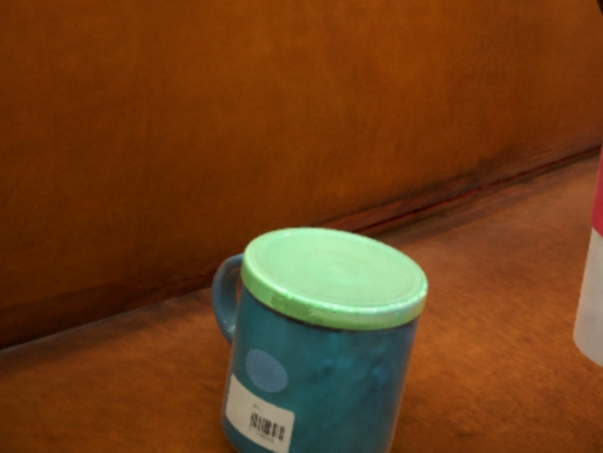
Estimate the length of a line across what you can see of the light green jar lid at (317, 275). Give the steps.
Real size ≈ 8.3 cm
Edge pixels: (242, 263), (427, 294)
Size in pixels = √((427 − 242)² + (294 − 263)²) = 188 px
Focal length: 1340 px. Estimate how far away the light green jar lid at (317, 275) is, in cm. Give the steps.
Distance from the camera = focal length × real size / size in pixels = 1340 × 8.3 / 188 = 59.2 cm
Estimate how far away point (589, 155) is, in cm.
115.2
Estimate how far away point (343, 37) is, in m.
0.792
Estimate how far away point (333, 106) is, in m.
0.792
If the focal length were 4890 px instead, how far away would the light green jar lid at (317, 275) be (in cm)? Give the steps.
Distance from the camera = focal length × real size / size in pixels = 4890 × 8.3 / 188 = 215.9 cm
